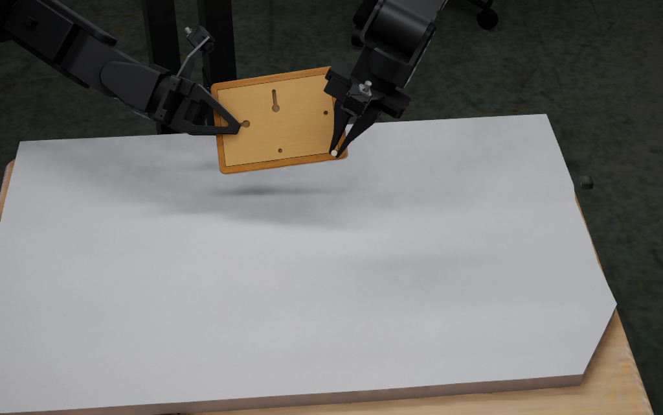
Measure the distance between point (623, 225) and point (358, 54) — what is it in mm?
909

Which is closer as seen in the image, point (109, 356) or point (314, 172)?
point (109, 356)

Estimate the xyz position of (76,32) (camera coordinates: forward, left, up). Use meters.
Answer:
(1.613, 0.348, 0.238)

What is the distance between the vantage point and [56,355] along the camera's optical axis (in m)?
1.409

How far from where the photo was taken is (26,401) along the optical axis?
4.451 feet

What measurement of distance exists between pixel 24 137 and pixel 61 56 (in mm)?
1373

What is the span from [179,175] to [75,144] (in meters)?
0.174

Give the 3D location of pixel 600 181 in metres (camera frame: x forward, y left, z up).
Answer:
(2.782, -0.632, 0.062)

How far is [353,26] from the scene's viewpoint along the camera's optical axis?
10.815 ft

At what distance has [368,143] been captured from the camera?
1.713 meters

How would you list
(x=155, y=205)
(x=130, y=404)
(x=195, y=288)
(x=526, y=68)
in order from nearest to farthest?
(x=130, y=404)
(x=195, y=288)
(x=155, y=205)
(x=526, y=68)

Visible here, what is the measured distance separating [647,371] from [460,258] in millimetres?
965

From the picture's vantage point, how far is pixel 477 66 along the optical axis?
314.5 cm

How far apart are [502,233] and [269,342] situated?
14.00 inches

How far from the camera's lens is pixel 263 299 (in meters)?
1.476

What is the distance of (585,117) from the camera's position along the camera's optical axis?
297.2 centimetres

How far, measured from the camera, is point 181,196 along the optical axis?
64.06 inches

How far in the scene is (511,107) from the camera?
9.855 ft

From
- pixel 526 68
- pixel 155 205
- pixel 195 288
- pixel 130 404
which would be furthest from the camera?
pixel 526 68

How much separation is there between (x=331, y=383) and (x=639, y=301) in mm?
1287

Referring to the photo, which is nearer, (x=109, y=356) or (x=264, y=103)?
(x=109, y=356)

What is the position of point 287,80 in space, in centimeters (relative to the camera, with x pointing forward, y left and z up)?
(155.1, 5.7, 16.7)

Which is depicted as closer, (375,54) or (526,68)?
(375,54)
